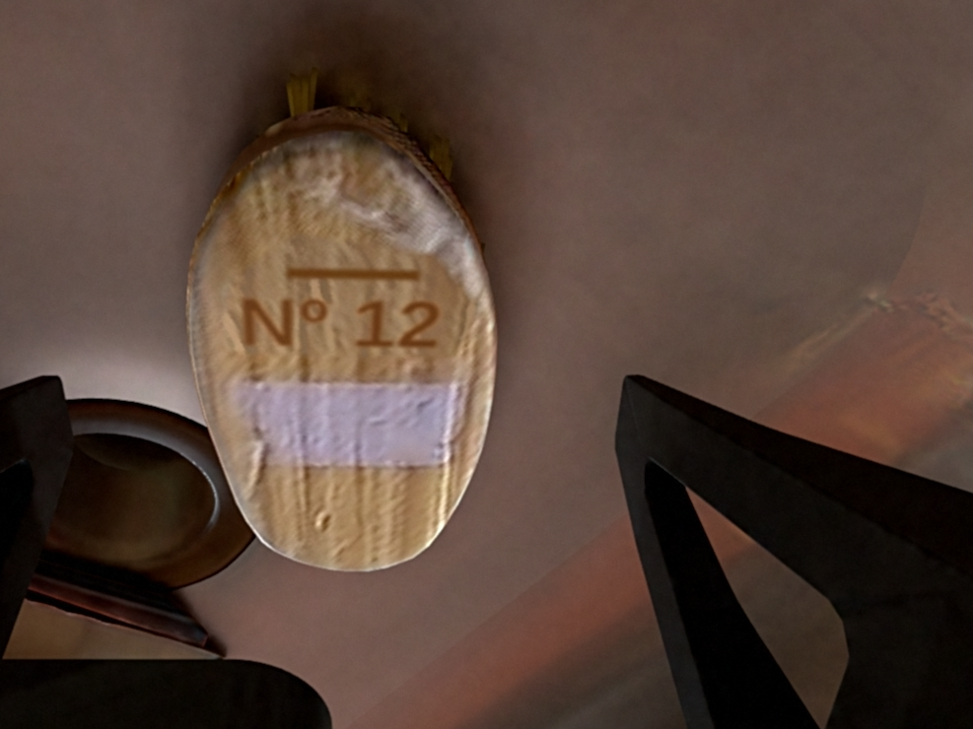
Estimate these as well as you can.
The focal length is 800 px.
Lining the jaws up with the wooden oval scrub brush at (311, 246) requires a translation of 0.6 centimetres left and 1.9 centimetres up.
The horizontal offset in the image from the tool tip to the point at (35, 267) is 7.0 centimetres left.
Distance from the claw tips to the point at (488, 71) is estimated at 6.9 centimetres.
Along the tool axis, the wooden oval scrub brush sits beyond the tool tip by 2.1 centimetres.
